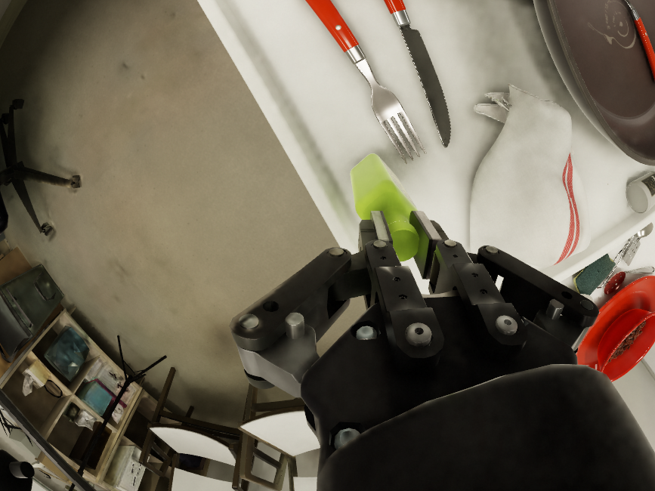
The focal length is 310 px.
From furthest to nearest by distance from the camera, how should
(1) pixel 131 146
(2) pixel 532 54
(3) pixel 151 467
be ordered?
(3) pixel 151 467 → (1) pixel 131 146 → (2) pixel 532 54

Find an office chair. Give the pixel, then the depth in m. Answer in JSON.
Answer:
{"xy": [11, 174], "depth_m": 0.825}

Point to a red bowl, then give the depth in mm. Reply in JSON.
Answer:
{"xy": [626, 362], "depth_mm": 345}

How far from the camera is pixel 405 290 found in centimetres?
9.1

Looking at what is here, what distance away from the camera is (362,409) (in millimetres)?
62

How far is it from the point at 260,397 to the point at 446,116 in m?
1.778

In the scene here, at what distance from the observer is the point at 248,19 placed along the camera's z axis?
20.2cm

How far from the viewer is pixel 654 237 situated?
275mm

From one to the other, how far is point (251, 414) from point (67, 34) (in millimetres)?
1824

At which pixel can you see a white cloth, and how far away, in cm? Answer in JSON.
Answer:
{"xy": [546, 228], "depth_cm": 22.0}

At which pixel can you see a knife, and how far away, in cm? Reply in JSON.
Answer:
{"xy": [393, 2], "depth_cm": 18.6}

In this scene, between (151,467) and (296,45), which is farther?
(151,467)

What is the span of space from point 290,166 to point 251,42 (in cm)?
79.7

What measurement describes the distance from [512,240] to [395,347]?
23.8cm

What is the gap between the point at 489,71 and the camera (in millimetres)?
211

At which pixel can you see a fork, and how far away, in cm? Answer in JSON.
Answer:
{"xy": [317, 2], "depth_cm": 18.7}

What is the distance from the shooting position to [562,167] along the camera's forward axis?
21.3cm

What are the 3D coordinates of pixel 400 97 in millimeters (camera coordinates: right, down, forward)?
(61, -125, 230)

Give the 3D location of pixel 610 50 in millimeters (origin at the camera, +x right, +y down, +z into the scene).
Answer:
(300, -204, 173)

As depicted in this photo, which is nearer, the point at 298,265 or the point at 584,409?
the point at 584,409

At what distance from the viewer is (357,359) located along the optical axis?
2.98 inches

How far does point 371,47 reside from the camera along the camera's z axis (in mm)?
212
